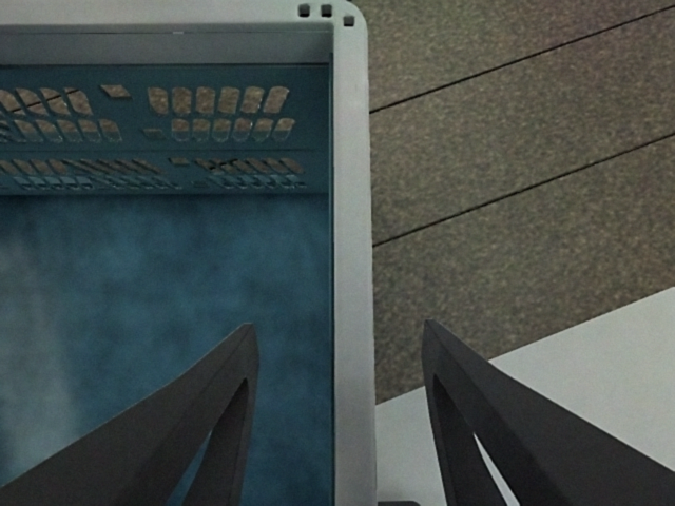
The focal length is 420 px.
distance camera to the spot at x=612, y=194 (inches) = 10.5
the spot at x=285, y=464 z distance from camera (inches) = 9.2
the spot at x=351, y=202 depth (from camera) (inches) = 4.4
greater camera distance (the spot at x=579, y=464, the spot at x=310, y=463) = spot at x=310, y=463
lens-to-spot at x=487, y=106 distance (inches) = 11.0
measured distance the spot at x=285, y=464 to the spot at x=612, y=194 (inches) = 10.1
